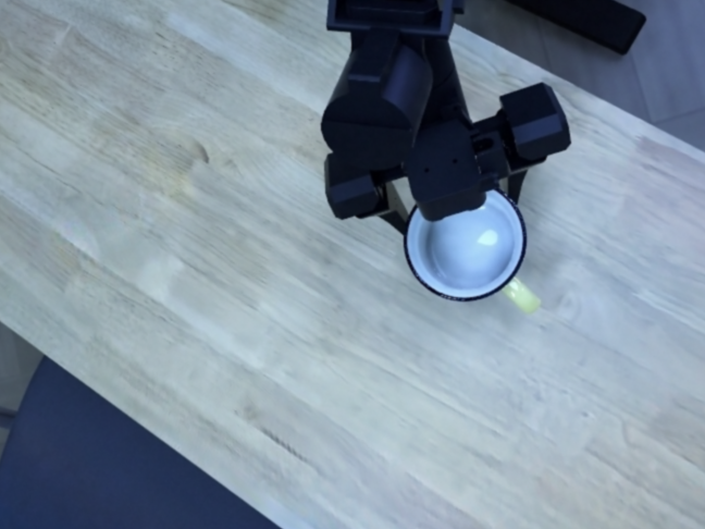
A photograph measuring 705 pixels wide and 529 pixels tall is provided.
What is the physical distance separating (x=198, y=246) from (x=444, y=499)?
0.351m

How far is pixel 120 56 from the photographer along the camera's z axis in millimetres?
738

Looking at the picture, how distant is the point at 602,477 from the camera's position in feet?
2.021

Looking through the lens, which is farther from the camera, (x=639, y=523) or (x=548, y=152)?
(x=639, y=523)

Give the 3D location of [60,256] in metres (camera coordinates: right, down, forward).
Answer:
(-0.320, -0.009, 0.745)

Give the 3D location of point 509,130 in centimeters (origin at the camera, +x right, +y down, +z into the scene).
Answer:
(11.9, -10.2, 52.2)

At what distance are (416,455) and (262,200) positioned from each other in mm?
294

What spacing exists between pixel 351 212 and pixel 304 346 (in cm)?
19.5

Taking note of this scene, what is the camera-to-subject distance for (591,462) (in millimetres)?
618

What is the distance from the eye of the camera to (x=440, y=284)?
55.3 cm

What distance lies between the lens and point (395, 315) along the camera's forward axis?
0.662 meters

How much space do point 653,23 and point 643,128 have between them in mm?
791

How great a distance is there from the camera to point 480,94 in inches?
25.69

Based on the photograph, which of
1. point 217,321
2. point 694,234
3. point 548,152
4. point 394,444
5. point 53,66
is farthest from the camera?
point 53,66

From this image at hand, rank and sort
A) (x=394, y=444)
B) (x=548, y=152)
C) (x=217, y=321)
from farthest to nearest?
(x=217, y=321) → (x=394, y=444) → (x=548, y=152)

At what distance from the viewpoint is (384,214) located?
0.561 meters

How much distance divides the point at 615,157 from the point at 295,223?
1.009ft

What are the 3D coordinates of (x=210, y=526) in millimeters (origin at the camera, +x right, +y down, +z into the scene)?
(-197, 363, 943)

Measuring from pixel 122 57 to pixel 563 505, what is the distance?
634 mm

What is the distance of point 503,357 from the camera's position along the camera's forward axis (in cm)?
63.9

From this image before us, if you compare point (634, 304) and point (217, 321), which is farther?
point (217, 321)

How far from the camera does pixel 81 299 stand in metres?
0.738

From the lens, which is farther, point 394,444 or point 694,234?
point 394,444
